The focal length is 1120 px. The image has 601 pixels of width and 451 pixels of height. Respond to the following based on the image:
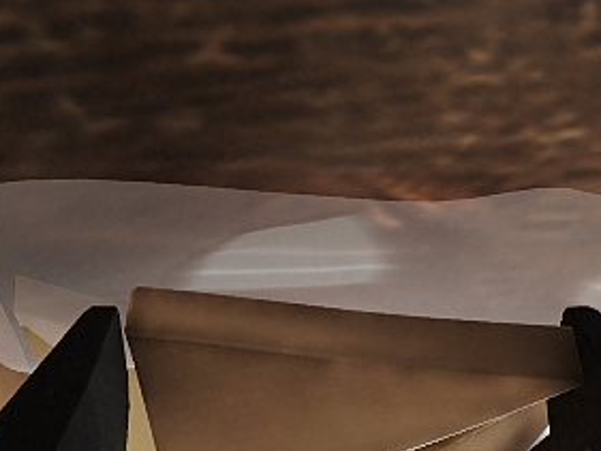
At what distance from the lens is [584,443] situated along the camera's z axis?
0.107 m

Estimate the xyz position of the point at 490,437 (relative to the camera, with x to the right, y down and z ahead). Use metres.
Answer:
(0.031, 0.034, 0.179)

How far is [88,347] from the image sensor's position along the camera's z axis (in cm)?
10.5

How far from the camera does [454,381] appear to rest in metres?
0.110

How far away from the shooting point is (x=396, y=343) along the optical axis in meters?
0.111

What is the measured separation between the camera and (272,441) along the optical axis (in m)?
0.124

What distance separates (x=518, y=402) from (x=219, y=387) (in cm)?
3.1

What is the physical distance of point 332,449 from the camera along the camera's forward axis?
123 millimetres

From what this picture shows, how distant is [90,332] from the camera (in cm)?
10.8

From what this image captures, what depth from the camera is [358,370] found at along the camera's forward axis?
0.364 ft

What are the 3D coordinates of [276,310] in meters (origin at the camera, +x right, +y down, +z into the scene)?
(-0.002, 0.009, 0.115)
